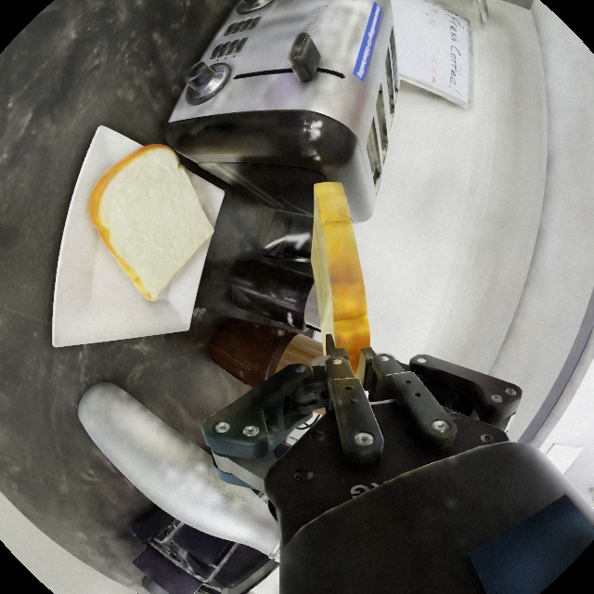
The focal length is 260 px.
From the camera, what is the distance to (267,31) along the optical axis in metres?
0.156

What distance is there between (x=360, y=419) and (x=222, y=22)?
39.8 centimetres

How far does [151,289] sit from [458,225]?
0.505m

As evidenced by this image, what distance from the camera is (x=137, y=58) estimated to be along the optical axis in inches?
5.35

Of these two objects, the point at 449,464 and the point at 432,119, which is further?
the point at 432,119

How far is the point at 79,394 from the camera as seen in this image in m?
0.193

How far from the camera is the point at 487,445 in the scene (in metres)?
0.035

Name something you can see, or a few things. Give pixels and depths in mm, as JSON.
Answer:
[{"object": "brown container", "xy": [251, 362], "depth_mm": 364}, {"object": "dark jar", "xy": [276, 303], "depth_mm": 388}, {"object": "bread slice", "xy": [340, 260], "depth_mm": 155}, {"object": "silver water bottle", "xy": [174, 475], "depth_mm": 152}]

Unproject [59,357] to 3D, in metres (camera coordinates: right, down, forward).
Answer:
(-0.218, 0.056, 0.169)

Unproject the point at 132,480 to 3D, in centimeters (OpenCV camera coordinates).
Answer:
(-13.8, 15.4, 15.4)

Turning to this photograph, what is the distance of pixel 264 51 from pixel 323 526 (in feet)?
0.931

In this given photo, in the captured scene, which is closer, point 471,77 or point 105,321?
point 105,321

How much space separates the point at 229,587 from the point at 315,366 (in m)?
0.438

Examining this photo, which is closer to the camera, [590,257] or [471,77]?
[590,257]

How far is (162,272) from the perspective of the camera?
0.801 feet

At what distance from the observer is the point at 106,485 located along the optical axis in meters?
0.228

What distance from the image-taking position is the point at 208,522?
0.444 ft

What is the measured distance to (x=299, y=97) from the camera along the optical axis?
148 millimetres
